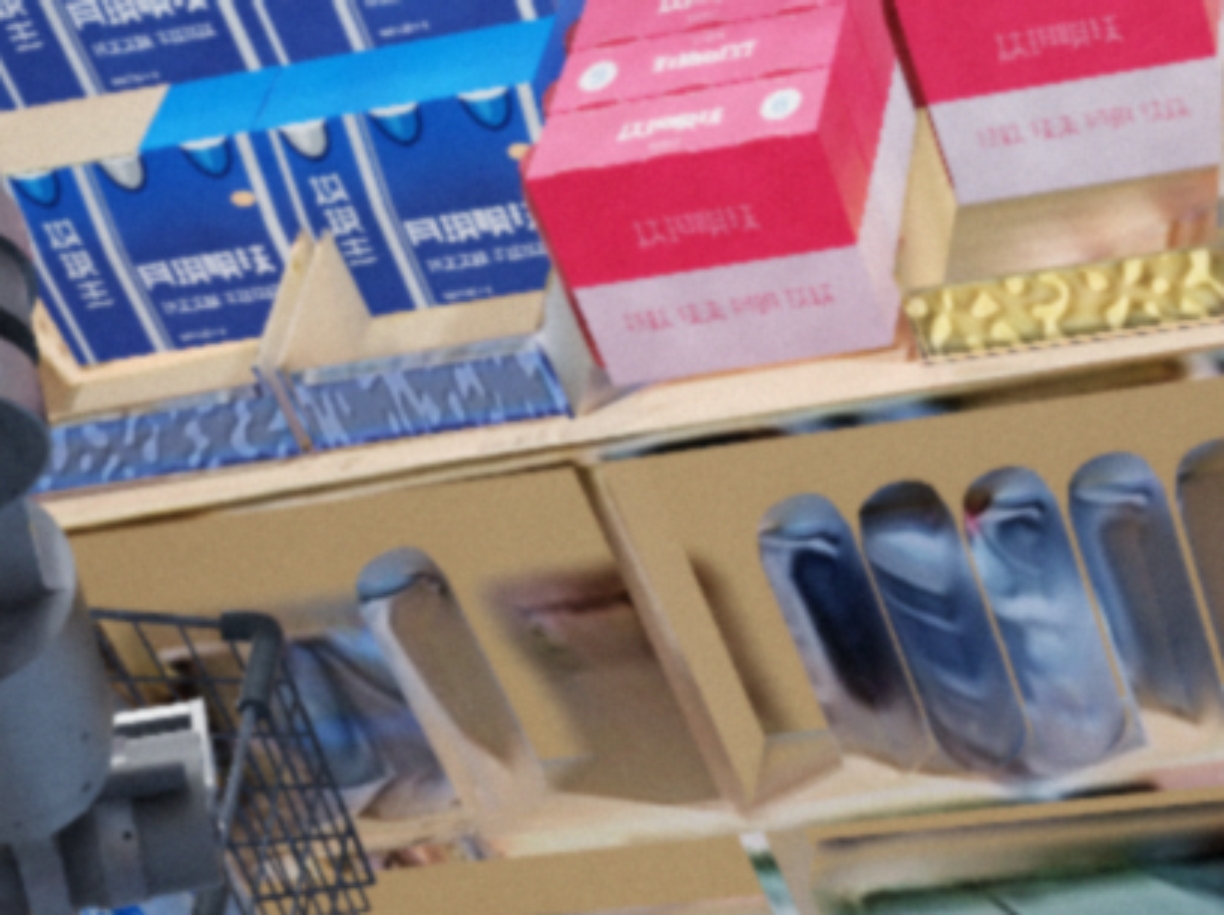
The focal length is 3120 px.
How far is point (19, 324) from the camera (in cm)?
116.9
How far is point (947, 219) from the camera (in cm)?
200.0
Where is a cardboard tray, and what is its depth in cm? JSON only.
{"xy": [1016, 288], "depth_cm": 187.0}
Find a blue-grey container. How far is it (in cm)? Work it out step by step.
Position in the image: (950, 599)
Edge pixels: (898, 642), (987, 609)
Apparent size = √((987 − 898)² + (642 − 609)²) = 95 px
Actual size ≈ 6.3 cm
Distance from the camera = focal length × actual size ÷ apparent size = 3120 × 6.3 ÷ 95 = 206.9 cm
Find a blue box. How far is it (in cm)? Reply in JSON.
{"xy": [193, 201], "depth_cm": 208.2}
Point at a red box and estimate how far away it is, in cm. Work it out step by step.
Position in the image: (740, 174)
Edge pixels: (551, 260), (876, 203)
Apparent size = √((876 − 551)² + (260 − 203)²) = 330 px
Actual size ≈ 20.4 cm
Distance from the camera = focal length × actual size ÷ apparent size = 3120 × 20.4 ÷ 330 = 192.9 cm
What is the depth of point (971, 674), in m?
2.076
